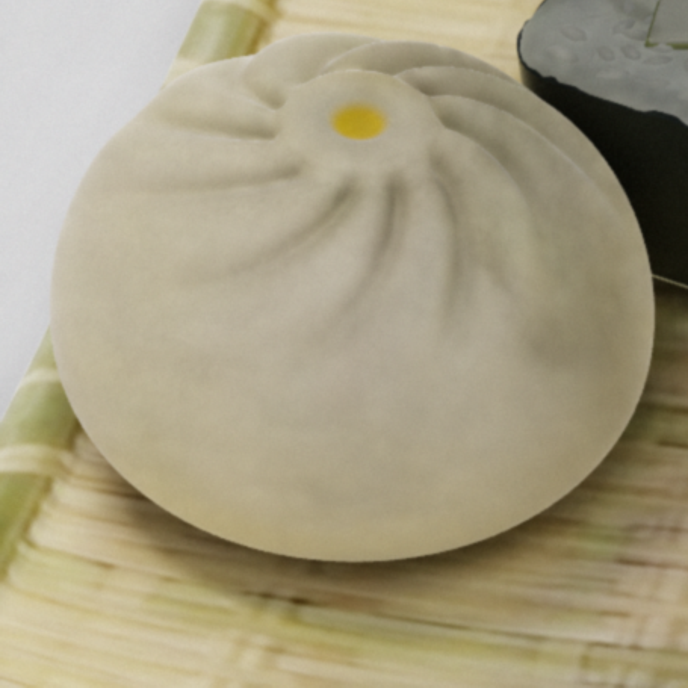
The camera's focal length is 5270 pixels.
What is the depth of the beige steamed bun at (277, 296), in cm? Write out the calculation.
Actual size ~ 5.7 cm
Opposite edges: (50, 296), (652, 296)
Size in the image = 652 - 50 = 602 px
Depth = focal length * actual size / size in the image = 5270 * 5.7 / 602 = 49.9 cm
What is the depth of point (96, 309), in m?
0.497
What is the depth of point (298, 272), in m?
0.487
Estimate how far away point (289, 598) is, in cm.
49.8
